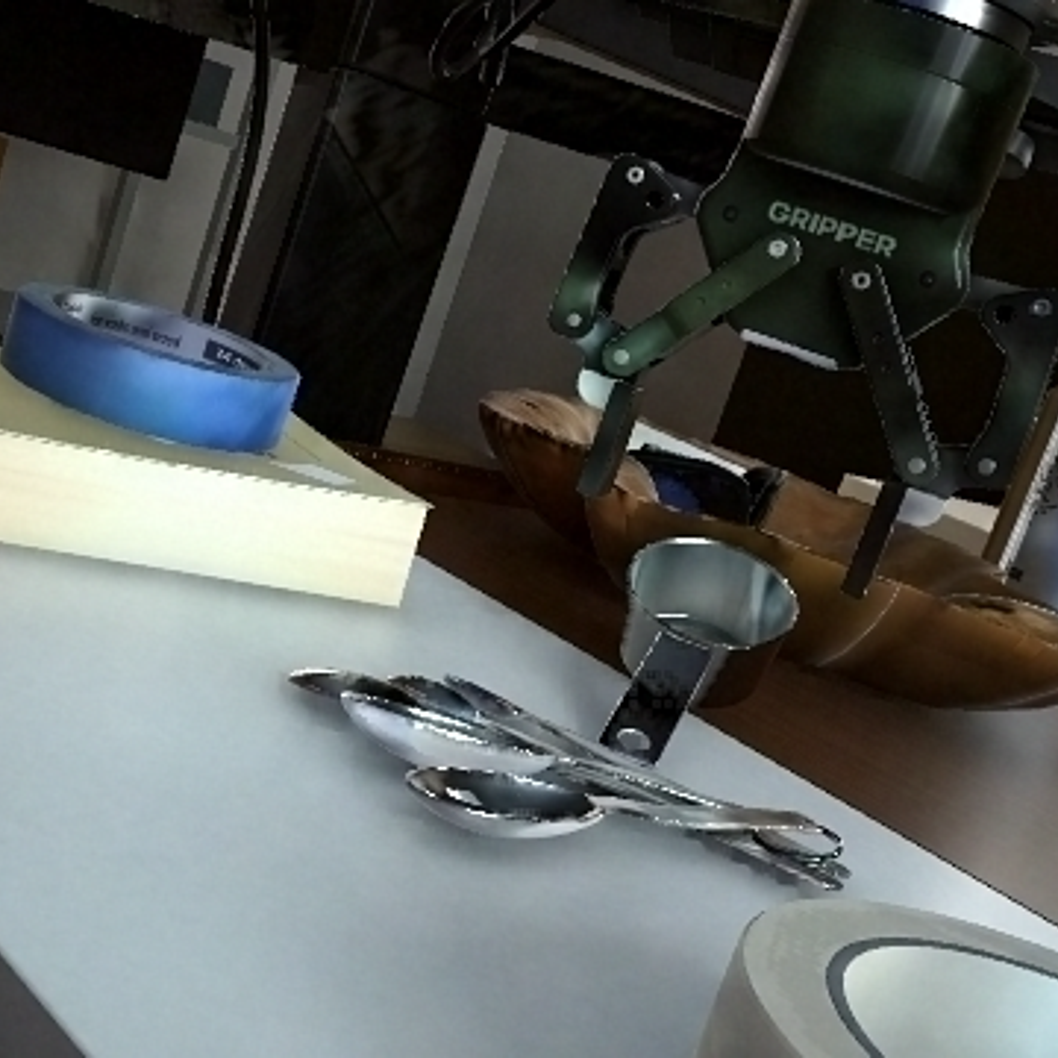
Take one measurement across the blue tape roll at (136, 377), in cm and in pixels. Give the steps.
True size: about 9.0 cm
Opposite edges: (7, 326), (287, 412)
Size in the image = sqrt((287 - 7)^2 + (412 - 326)^2) = 293 px
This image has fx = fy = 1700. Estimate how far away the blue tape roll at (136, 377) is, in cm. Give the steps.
Distance = focal length * true size / size in the image = 1700 * 9.0 / 293 = 52.2 cm
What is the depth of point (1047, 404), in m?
1.297
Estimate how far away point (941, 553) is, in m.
0.767
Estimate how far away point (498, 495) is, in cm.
79.7
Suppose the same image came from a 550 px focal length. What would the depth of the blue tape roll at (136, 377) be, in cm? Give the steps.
Distance = focal length * true size / size in the image = 550 * 9.0 / 293 = 16.9 cm
